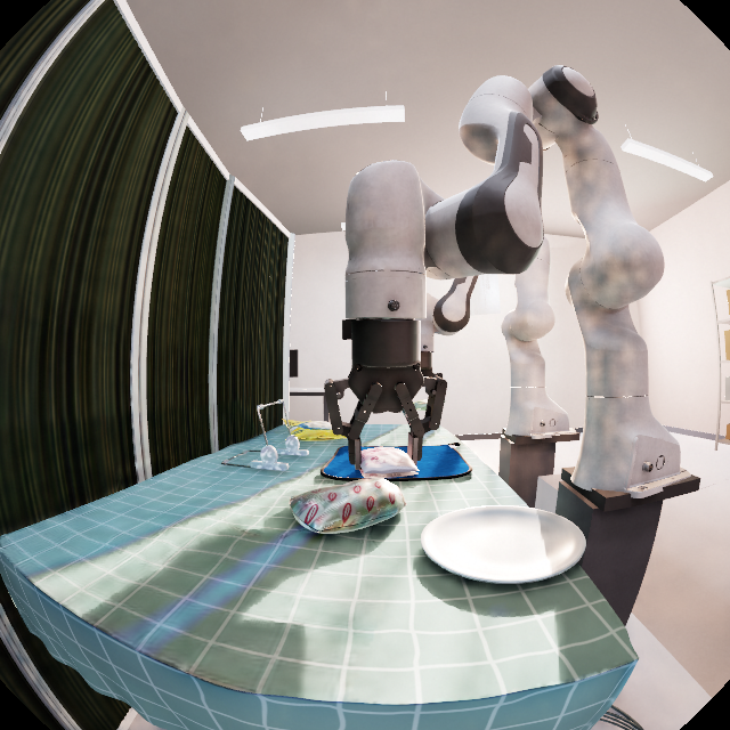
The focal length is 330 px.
Depth estimate for the pink packet at x=373, y=468, please.
[A] 19 inches [B] 26 inches [C] 37 inches [D] 13 inches
D
Which is nearer to us in this shot, the stand at x=270, y=454 or the silver packet at x=357, y=500?
[A] the silver packet [B] the stand
A
Relative to the camera, is point x=95, y=196 nearer than the white dish at x=556, y=550?
[A] Yes [B] No
B
Okay, how far behind point x=199, y=684 does point x=233, y=518 sit?
[A] 5 inches [B] 10 inches
B
